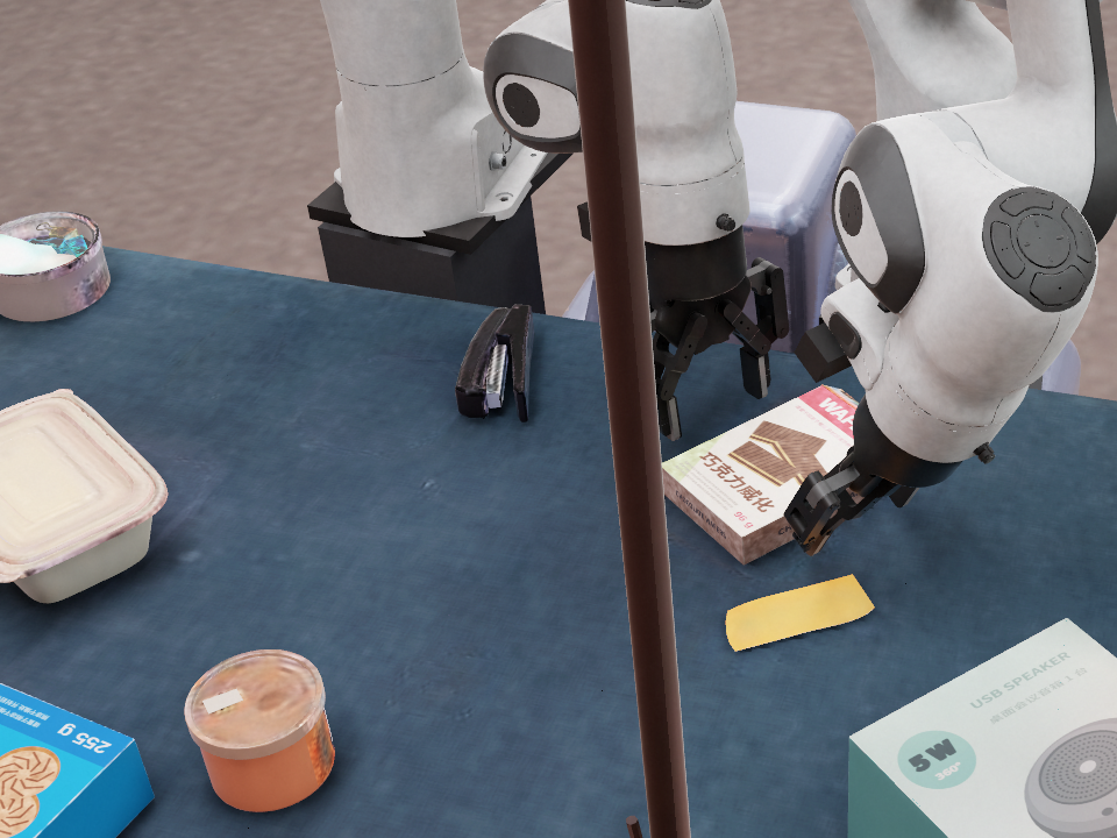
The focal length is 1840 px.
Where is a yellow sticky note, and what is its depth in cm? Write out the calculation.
Location: (749, 631)
Endpoints: (726, 630), (865, 594)
Apparent size = sqrt((865 - 726)^2 + (630 - 594)^2) = 144 px
True size: about 9.9 cm
Distance = focal length * true size / apparent size = 1840 * 9.9 / 144 = 126.5 cm
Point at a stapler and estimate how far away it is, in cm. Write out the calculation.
Location: (483, 374)
Endpoints: (463, 358), (530, 364)
Apparent size = sqrt((530 - 463)^2 + (364 - 358)^2) = 67 px
True size: about 5.3 cm
Distance = focal length * true size / apparent size = 1840 * 5.3 / 67 = 145.6 cm
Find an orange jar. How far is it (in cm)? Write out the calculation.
Location: (233, 783)
Endpoints: (212, 787), (333, 748)
Apparent size = sqrt((333 - 212)^2 + (787 - 748)^2) = 127 px
True size: about 7.4 cm
Distance = focal length * true size / apparent size = 1840 * 7.4 / 127 = 107.2 cm
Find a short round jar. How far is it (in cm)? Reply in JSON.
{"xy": [48, 307], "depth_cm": 154.3}
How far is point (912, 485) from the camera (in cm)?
115.5
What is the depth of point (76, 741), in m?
1.094
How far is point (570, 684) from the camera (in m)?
1.191
